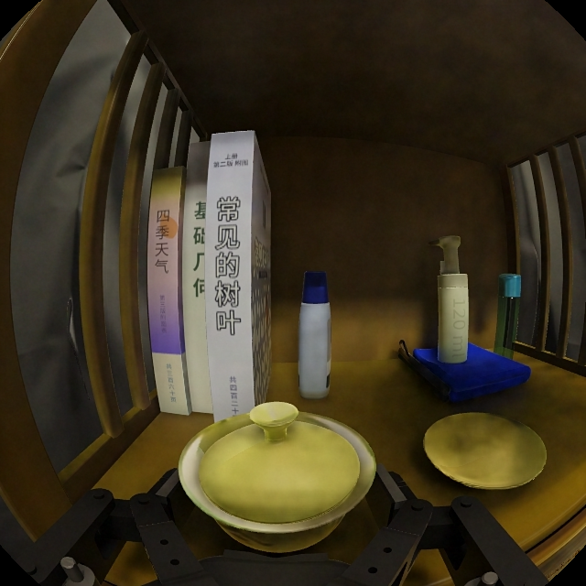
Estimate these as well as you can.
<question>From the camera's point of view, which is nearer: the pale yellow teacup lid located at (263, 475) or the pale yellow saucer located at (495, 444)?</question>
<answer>the pale yellow teacup lid</answer>
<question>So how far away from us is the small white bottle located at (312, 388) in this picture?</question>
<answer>roughly 26.7 centimeters</answer>
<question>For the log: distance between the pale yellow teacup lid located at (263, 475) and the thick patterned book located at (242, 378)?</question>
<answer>roughly 10.9 centimeters</answer>
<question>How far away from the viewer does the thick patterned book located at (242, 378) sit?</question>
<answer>roughly 18.9 centimeters</answer>
